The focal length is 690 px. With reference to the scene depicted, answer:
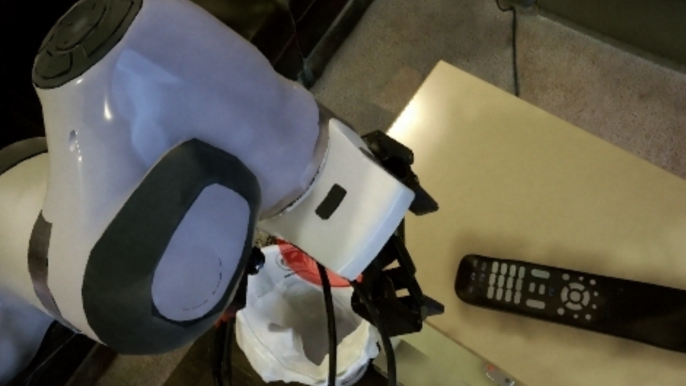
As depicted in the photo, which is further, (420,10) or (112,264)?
(420,10)

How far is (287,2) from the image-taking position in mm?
1831

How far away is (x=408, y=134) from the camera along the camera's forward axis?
0.747 metres

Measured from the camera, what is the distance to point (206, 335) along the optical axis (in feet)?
4.799

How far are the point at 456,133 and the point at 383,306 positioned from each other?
0.323 m

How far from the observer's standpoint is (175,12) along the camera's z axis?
321 millimetres

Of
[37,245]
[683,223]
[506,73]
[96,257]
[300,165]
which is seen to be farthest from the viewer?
[506,73]

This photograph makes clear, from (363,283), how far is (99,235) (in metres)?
0.214

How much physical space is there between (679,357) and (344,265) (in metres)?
0.398

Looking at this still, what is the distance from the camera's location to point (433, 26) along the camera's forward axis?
7.092 feet

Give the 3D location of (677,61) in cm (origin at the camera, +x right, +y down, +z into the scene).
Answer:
(93.1, -36.3, 193.2)

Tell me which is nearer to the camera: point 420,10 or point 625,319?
point 625,319

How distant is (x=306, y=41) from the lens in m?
1.985

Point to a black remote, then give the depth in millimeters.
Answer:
(651, 312), 612 millimeters

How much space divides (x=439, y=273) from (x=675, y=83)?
158.8 cm

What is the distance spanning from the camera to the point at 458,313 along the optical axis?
66.0cm

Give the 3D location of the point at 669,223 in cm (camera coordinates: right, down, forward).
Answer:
(31.5, 3.0, 66.6)

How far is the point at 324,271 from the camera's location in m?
0.431
